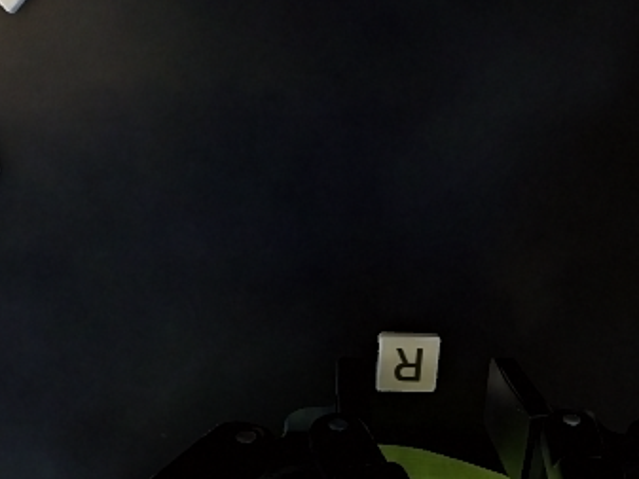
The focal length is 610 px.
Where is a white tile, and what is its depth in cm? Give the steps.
Location: (399, 370)
Opposite edges: (377, 361), (437, 363)
Span in the image = √((437 - 377)² + (363 - 361)²) = 60 px
Real span ≈ 1.9 cm
Distance = focal length · real span / span in the image = 610 · 1.9 / 60 = 19.3 cm
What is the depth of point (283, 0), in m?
0.17
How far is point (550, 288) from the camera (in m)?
0.18
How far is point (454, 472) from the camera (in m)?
0.17
